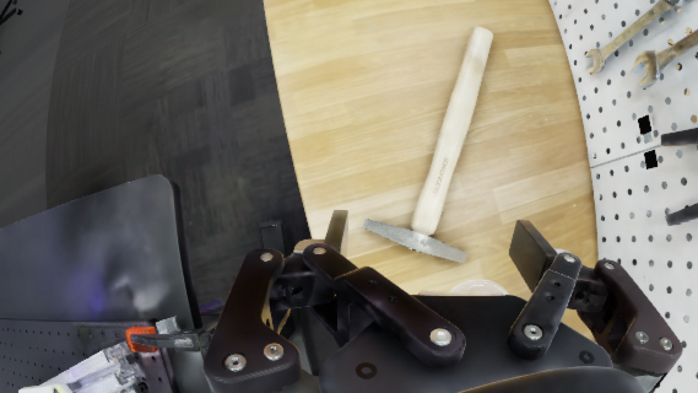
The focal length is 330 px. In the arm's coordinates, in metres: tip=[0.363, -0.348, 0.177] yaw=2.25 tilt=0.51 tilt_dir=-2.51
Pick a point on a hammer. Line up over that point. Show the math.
Hammer: at (450, 145)
Going straight down, the gripper lands at: (400, 228)
Gap right in the picture: about 0.046 m
Gap up in the picture: about 0.085 m
Picture right, in the arm's axes = (cos(yaw), sin(yaw)) = (cos(2.25), sin(2.25)) = (-0.628, 0.778)
Picture up, in the arm's axes = (-sin(yaw), cos(yaw)) = (-0.778, -0.628)
Move = gap right * picture right + gap up * picture up = 0.046 * (-0.628, 0.778) + 0.085 * (-0.778, -0.628) = (-0.095, -0.018) m
Target = tip + move = (0.363, -0.348) + (-0.095, -0.018) = (0.268, -0.366) m
Distance to move = sqrt((-0.095)^2 + (-0.018)^2) = 0.097 m
Lined up before moving (within 0.02 m)? 0.097 >= 0.02, so no
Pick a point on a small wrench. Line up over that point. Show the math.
Small wrench: at (645, 20)
Going straight down, the gripper lands at: (400, 228)
Gap right in the picture: about 0.214 m
Gap up in the picture: about 0.197 m
Picture right, in the arm's axes = (cos(yaw), sin(yaw)) = (cos(2.25), sin(2.25)) = (-0.628, 0.778)
Picture up, in the arm's axes = (-sin(yaw), cos(yaw)) = (-0.778, -0.628)
Move = gap right * picture right + gap up * picture up = 0.214 * (-0.628, 0.778) + 0.197 * (-0.778, -0.628) = (-0.288, 0.043) m
Target = tip + move = (0.363, -0.348) + (-0.288, 0.043) = (0.075, -0.305) m
Distance to move = sqrt((-0.288)^2 + 0.043^2) = 0.291 m
Lined up before moving (within 0.02 m)? 0.291 >= 0.02, so no
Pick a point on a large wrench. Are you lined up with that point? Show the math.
Large wrench: at (655, 64)
Going straight down, the gripper lands at: (400, 228)
Gap right in the picture: about 0.202 m
Gap up in the picture: about 0.142 m
Picture right, in the arm's axes = (cos(yaw), sin(yaw)) = (cos(2.25), sin(2.25)) = (-0.628, 0.778)
Picture up, in the arm's axes = (-sin(yaw), cos(yaw)) = (-0.778, -0.628)
Move = gap right * picture right + gap up * picture up = 0.202 * (-0.628, 0.778) + 0.142 * (-0.778, -0.628) = (-0.237, 0.068) m
Target = tip + move = (0.363, -0.348) + (-0.237, 0.068) = (0.126, -0.280) m
Distance to move = sqrt((-0.237)^2 + 0.068^2) = 0.247 m
Lined up (within 0.02 m)? 0.247 >= 0.02, so no
